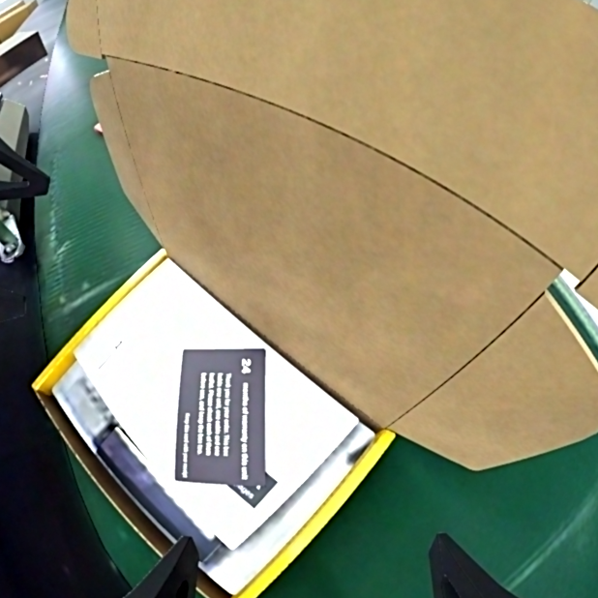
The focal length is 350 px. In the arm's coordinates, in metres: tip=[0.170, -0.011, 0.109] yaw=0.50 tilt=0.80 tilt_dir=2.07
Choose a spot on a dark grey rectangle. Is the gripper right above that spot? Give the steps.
Dark grey rectangle: at (222, 398)
Spot straight below the gripper: (311, 510)
Error right in the picture ≈ -0.052 m
Error up in the picture ≈ 0.069 m
Picture right, in the arm's axes = (cos(yaw), sin(yaw)) = (cos(0.50), sin(0.50)) = (0.878, 0.479)
Picture up, in the arm's axes = (-sin(yaw), cos(yaw)) = (-0.479, 0.878)
Move = error right × picture right + error up × picture up = -0.052 × (0.878, 0.479) + 0.069 × (-0.479, 0.878) = (-0.079, 0.036) m
Goal = tip + move = (0.170, -0.011) + (-0.079, 0.036) = (0.091, 0.025) m
Length of the move = √((-0.079)² + 0.036²) = 0.087 m
Lined up (within 0.02 m)? 0.087 ≥ 0.02, so no
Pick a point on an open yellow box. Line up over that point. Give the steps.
Open yellow box: at (278, 146)
Spot straight below the gripper: (311, 510)
Error right in the picture ≈ -0.011 m
Error up in the picture ≈ 0.112 m
Picture right, in the arm's axes = (cos(yaw), sin(yaw)) = (cos(0.50), sin(0.50)) = (0.878, 0.479)
Picture up, in the arm's axes = (-sin(yaw), cos(yaw)) = (-0.479, 0.878)
Move = error right × picture right + error up × picture up = -0.011 × (0.878, 0.479) + 0.112 × (-0.479, 0.878) = (-0.063, 0.093) m
Goal = tip + move = (0.170, -0.011) + (-0.063, 0.093) = (0.107, 0.082) m
Length of the move = √((-0.063)² + 0.093²) = 0.112 m
Lined up already (within 0.02 m)? 0.112 ≥ 0.02, so no
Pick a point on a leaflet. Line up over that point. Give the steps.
Leaflet: at (135, 347)
Spot straight below the gripper: (311, 510)
Error right in the picture ≈ -0.115 m
Error up in the picture ≈ 0.100 m
Picture right, in the arm's axes = (cos(yaw), sin(yaw)) = (cos(0.50), sin(0.50)) = (0.878, 0.479)
Picture up, in the arm's axes = (-sin(yaw), cos(yaw)) = (-0.479, 0.878)
Move = error right × picture right + error up × picture up = -0.115 × (0.878, 0.479) + 0.100 × (-0.479, 0.878) = (-0.149, 0.033) m
Goal = tip + move = (0.170, -0.011) + (-0.149, 0.033) = (0.021, 0.022) m
Length of the move = √((-0.149)² + 0.033²) = 0.153 m
Lined up already (within 0.02 m)? 0.153 ≥ 0.02, so no
